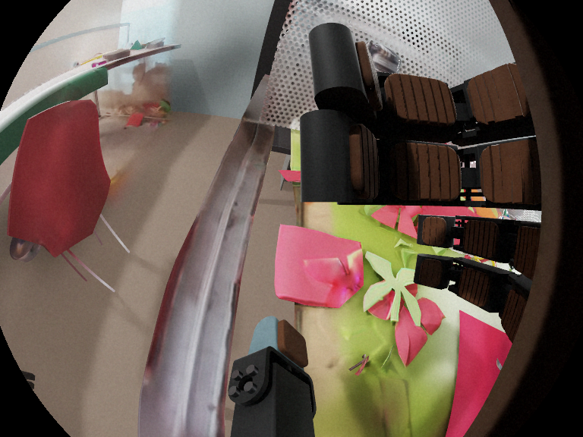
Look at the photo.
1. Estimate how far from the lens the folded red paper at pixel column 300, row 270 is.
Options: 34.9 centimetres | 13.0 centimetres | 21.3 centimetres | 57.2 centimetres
21.3 centimetres
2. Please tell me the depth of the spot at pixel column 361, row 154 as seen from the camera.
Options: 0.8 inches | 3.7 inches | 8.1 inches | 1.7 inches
1.7 inches
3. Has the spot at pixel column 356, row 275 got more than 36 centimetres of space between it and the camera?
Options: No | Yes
No
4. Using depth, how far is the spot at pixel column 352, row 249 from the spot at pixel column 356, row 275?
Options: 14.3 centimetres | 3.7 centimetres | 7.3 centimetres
3.7 centimetres
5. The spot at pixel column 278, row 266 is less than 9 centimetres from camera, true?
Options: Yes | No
No
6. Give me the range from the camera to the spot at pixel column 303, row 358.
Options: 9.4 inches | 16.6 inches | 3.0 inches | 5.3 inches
3.0 inches
